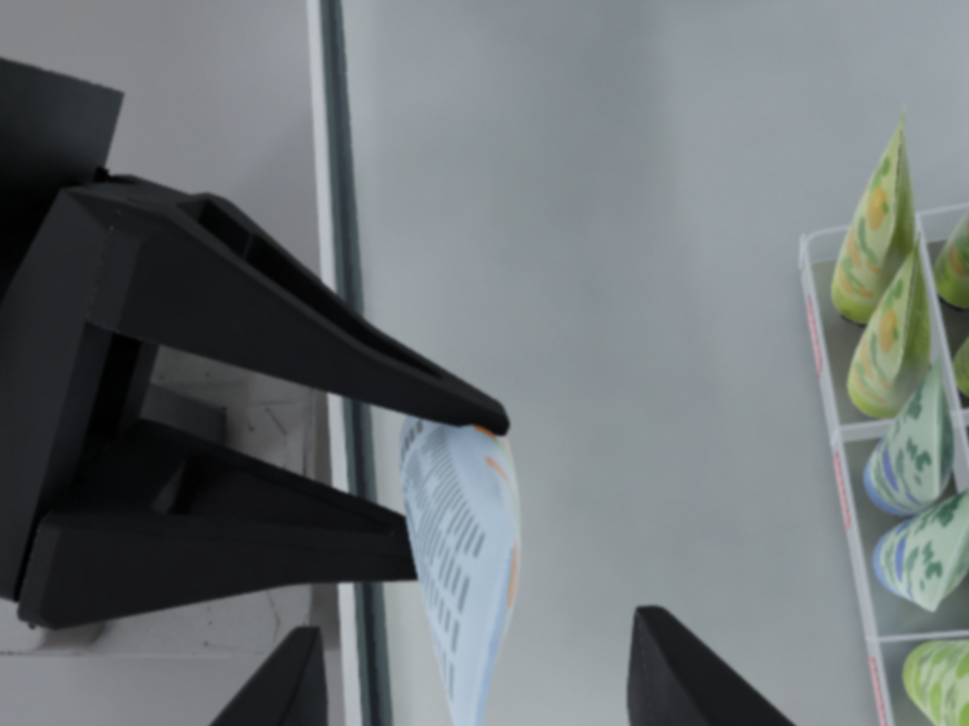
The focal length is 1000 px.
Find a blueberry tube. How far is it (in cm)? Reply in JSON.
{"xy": [919, 435], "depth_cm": 25.9}
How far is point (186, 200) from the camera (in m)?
0.18
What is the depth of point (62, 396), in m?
0.16
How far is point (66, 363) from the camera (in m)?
0.16
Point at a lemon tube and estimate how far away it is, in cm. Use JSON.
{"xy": [886, 391], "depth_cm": 29.5}
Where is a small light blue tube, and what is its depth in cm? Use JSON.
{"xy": [473, 532], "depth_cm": 13.9}
